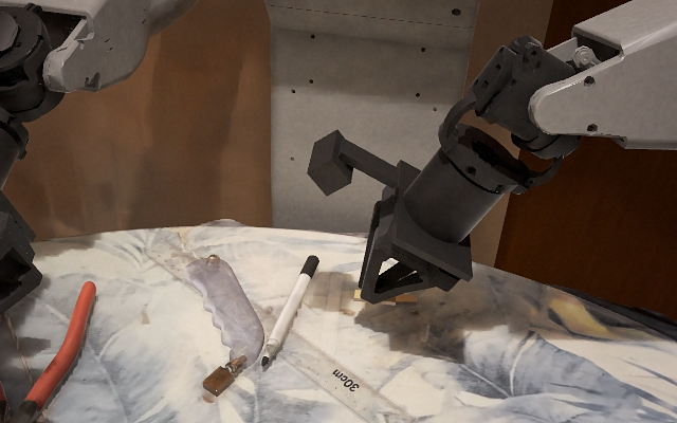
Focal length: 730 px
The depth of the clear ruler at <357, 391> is 57.8 centimetres.
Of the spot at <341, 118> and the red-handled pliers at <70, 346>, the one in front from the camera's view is the red-handled pliers at <70, 346>.
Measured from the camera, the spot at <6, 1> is 56.5 centimetres away.
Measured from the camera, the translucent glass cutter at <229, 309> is 62.3 centimetres away.
